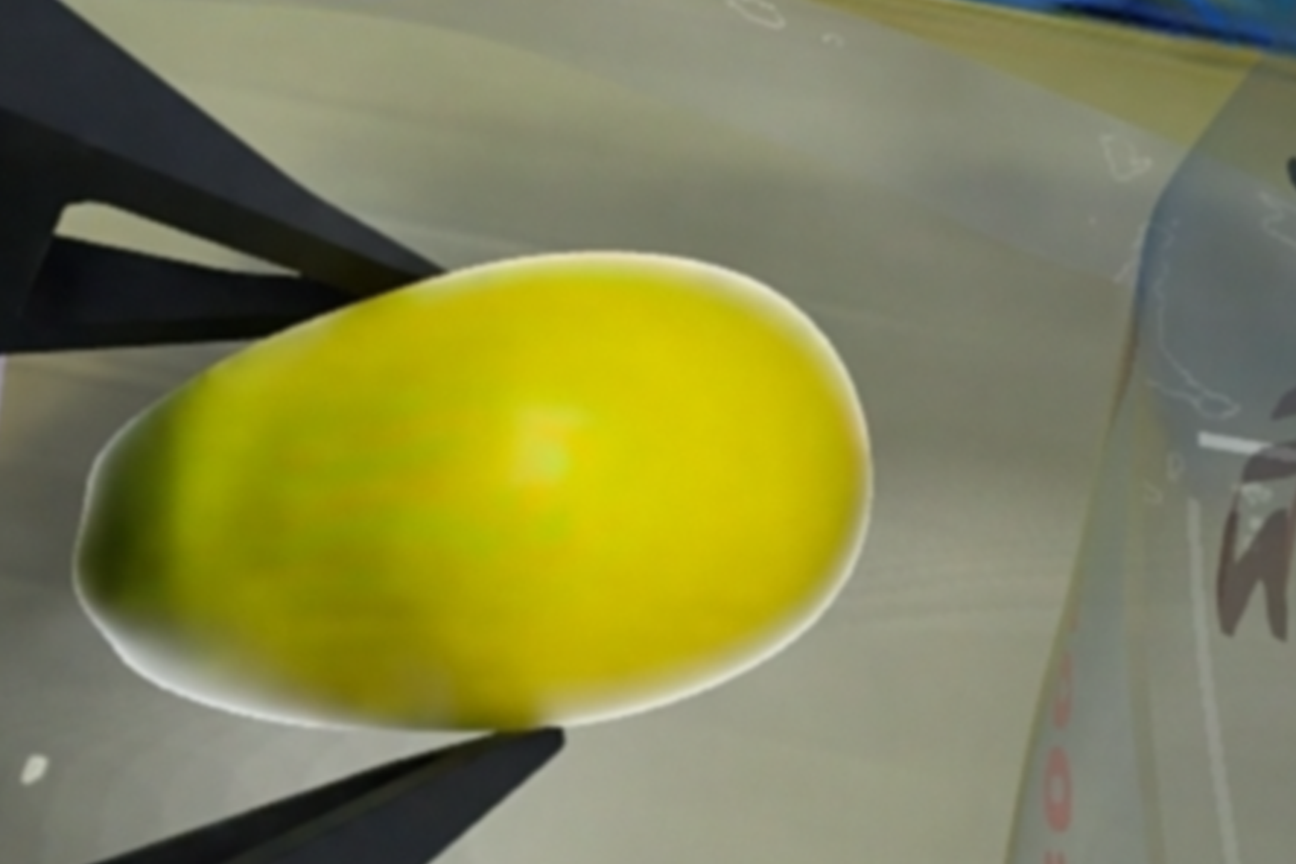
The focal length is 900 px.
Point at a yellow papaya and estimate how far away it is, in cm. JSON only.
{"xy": [497, 459], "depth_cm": 10.5}
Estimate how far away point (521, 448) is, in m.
0.105
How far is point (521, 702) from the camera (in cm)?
11.1
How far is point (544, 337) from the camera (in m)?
0.112
